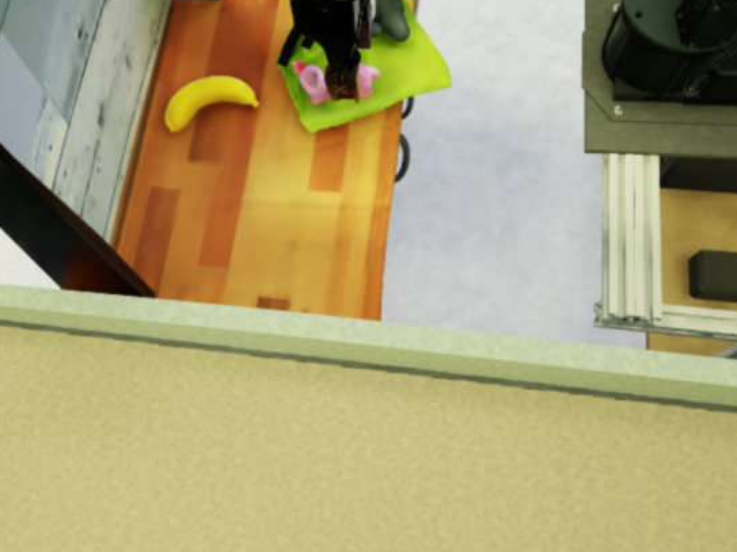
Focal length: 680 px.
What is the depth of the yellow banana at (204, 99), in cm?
63.3
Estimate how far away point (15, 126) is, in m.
0.455
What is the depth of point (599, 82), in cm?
60.5
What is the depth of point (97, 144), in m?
0.581
